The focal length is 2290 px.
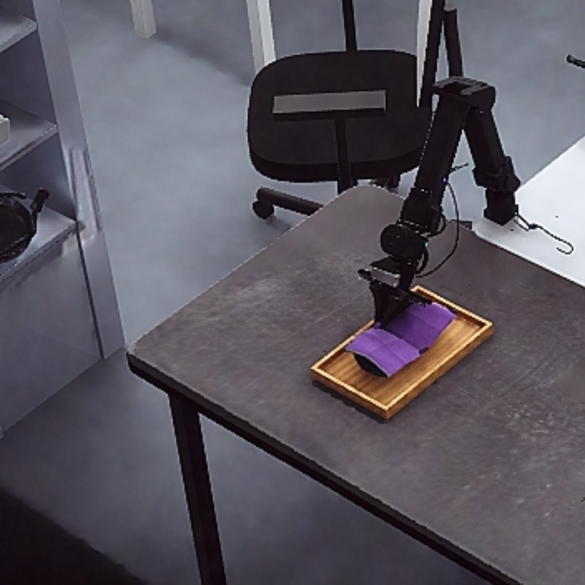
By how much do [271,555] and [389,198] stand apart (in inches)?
34.62

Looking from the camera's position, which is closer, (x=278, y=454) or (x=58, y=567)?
(x=278, y=454)

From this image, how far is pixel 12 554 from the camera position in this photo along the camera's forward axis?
5.280 m

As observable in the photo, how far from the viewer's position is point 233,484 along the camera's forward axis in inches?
212.15

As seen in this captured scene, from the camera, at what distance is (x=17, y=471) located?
5.494m

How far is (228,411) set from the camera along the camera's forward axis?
14.673 feet

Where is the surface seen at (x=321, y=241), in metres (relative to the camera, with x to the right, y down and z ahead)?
(0.062, -0.107, 4.855)

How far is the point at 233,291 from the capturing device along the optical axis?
4.754m

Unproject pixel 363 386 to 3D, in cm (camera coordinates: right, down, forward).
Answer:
(13.8, 18.4, 447.9)

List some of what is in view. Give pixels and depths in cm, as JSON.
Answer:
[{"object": "wooden tray wall", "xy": [431, 376], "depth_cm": 446.8}]

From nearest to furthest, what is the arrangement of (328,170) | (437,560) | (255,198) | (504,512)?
(504,512) → (437,560) → (328,170) → (255,198)

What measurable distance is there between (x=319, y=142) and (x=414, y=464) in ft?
4.812

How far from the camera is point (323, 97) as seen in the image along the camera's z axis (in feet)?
17.587

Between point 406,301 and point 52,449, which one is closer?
point 406,301

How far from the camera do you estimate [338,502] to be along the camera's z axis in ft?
17.418

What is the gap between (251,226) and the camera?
614.2cm

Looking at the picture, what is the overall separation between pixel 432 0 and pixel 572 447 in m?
1.347

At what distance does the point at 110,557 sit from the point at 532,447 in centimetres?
131.2
